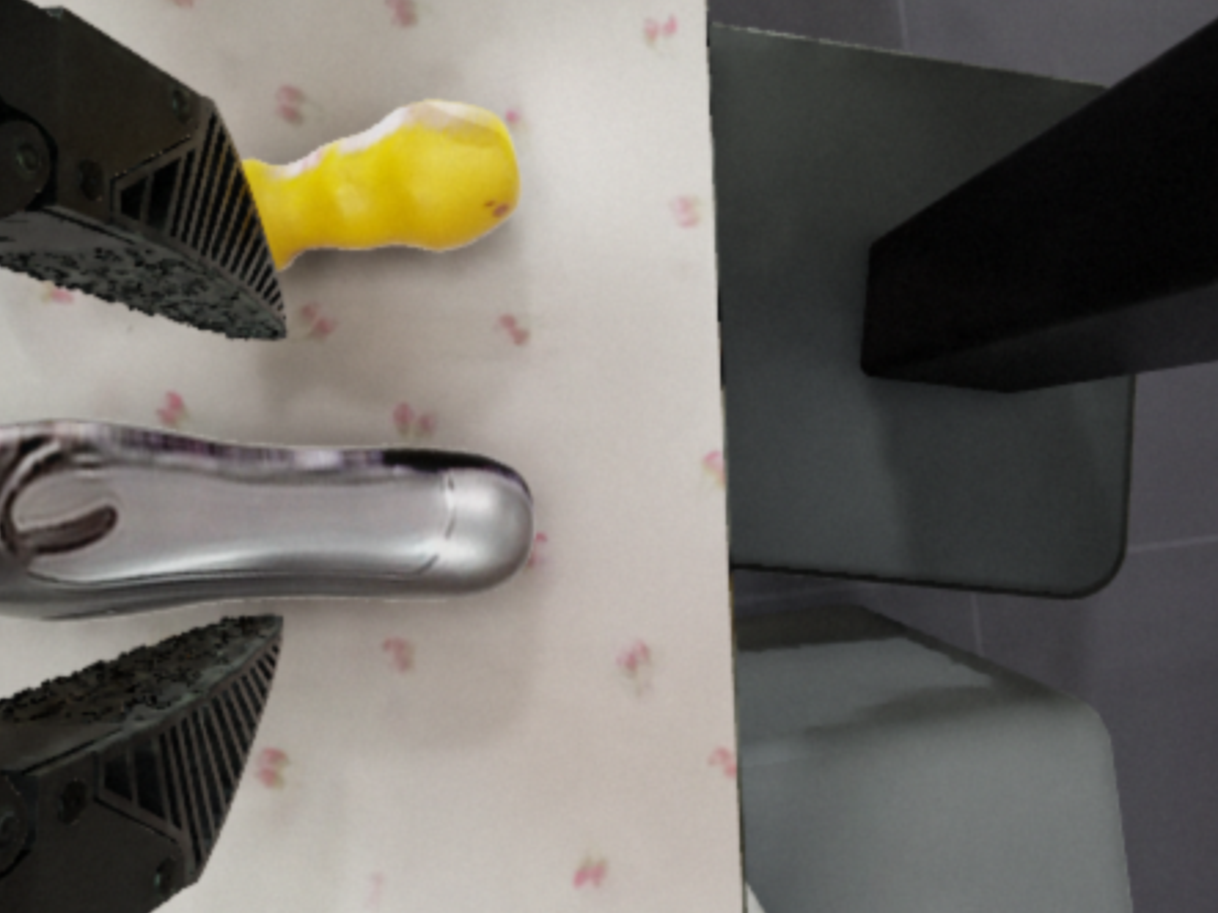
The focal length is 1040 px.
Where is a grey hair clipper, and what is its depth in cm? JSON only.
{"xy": [224, 507], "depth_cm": 21.3}
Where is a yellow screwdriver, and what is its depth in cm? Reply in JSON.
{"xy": [358, 204], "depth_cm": 22.6}
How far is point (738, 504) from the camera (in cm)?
106.4
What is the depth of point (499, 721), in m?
0.246
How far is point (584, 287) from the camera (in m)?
0.257
